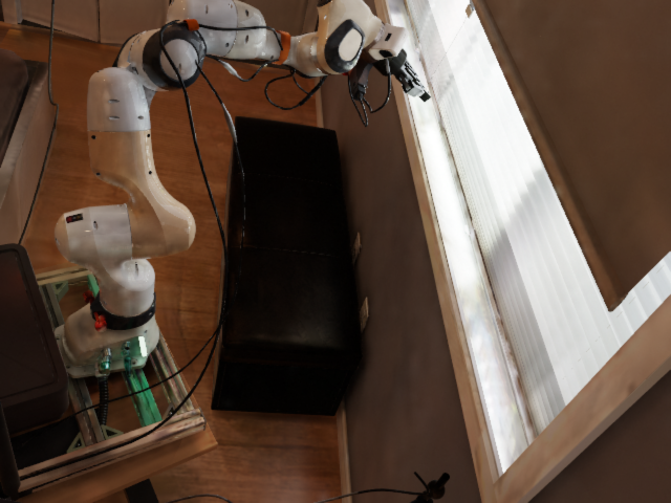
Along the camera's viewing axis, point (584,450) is 0.91 m out.
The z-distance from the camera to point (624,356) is 0.82 m.
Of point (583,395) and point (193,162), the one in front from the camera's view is point (583,395).
